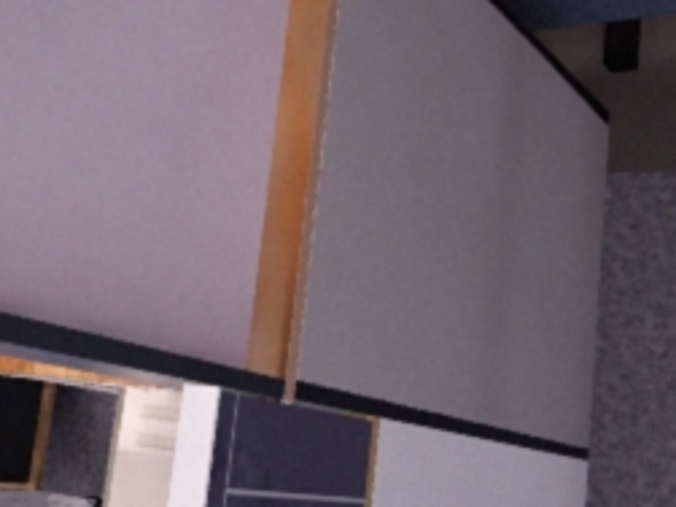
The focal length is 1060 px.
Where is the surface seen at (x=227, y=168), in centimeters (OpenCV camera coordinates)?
(-6.7, -5.1, 63.5)

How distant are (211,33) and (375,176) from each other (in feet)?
0.562

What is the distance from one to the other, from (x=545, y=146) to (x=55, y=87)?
622 millimetres

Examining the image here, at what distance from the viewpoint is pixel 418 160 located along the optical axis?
79.6 cm

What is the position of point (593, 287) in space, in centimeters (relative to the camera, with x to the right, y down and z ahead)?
(26.5, 3.5, 116.3)

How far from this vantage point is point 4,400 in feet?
4.442

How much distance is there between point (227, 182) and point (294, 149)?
0.057 meters

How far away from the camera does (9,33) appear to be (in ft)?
1.577

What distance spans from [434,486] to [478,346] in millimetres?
130

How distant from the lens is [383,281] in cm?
74.7

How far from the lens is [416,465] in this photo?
792 mm

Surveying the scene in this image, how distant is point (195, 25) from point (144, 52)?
51 mm

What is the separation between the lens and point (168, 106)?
1.920ft

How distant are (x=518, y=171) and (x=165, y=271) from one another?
0.472 metres

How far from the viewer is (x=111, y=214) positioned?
21.41 inches

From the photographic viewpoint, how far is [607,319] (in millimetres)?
1168

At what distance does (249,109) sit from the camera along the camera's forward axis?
0.655 metres

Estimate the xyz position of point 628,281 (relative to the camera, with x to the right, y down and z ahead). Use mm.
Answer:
(300, 29, 1166)
